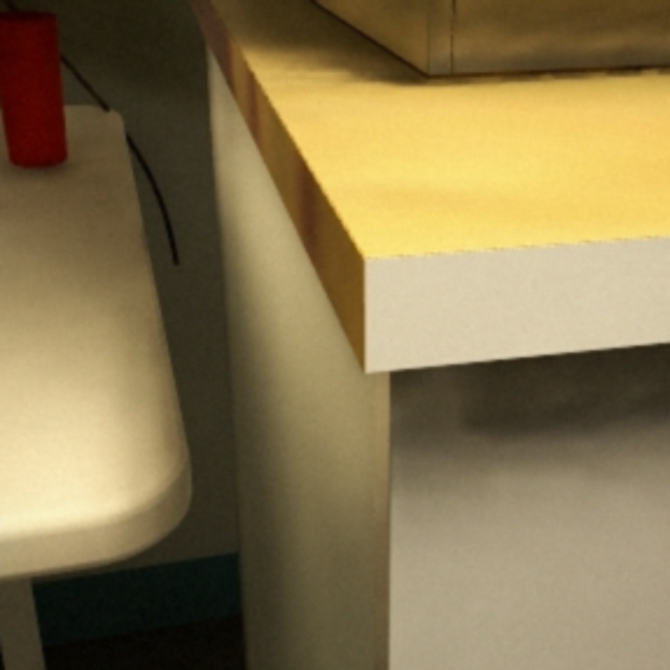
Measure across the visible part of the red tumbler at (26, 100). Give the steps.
Real size ~ 13.1 cm
Endpoints: (20, 12), (32, 167)
Apparent size = sqrt((32 - 20)**2 + (167 - 12)**2) = 155 px
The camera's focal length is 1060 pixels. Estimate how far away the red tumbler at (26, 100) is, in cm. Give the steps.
Depth = focal length * real size / apparent size = 1060 * 13.1 / 155 = 89.6 cm
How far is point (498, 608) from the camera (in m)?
0.304
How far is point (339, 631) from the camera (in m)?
0.397
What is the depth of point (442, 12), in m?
0.381
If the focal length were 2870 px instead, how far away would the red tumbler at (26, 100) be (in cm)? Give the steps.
Depth = focal length * real size / apparent size = 2870 * 13.1 / 155 = 242.6 cm
